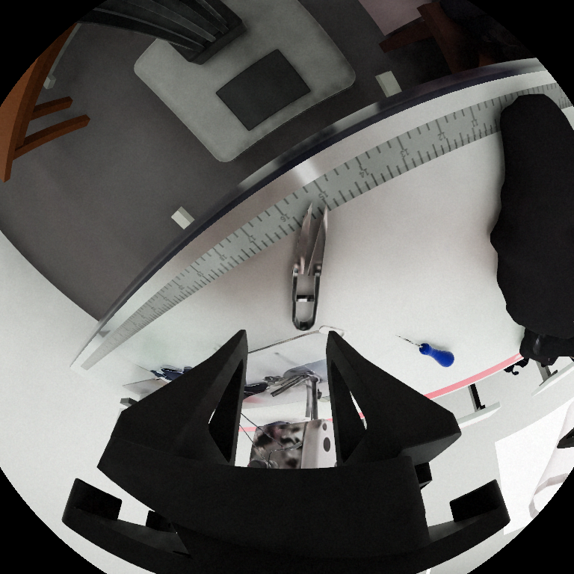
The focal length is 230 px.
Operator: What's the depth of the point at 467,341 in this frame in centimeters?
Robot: 23.0 cm
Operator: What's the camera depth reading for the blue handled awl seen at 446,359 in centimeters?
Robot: 22.6 cm
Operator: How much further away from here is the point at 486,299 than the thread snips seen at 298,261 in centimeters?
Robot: 2.7 cm
